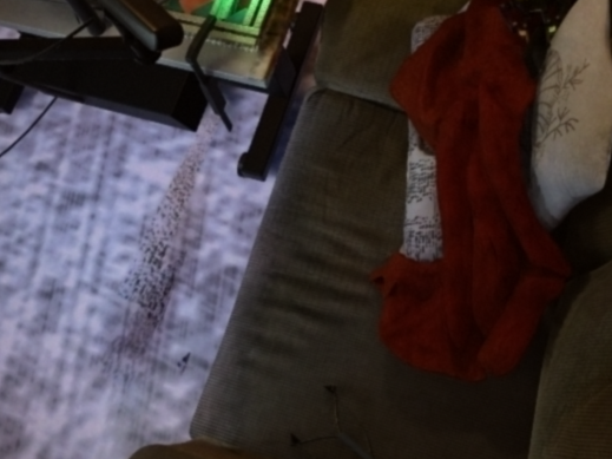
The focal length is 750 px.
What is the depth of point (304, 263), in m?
1.595
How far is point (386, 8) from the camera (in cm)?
180.0
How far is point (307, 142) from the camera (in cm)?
170.2
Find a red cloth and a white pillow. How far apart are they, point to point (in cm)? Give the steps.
Red cloth: at (460, 299), depth ≈ 138.7 cm
White pillow: at (585, 63), depth ≈ 130.8 cm
Gap across the image ≈ 47.2 cm
Depth gap = 138.7 − 130.8 = 7.9 cm
Total distance = √(gap across the image² + depth gap²) = √(47.2² + 7.9²) = 47.9 cm
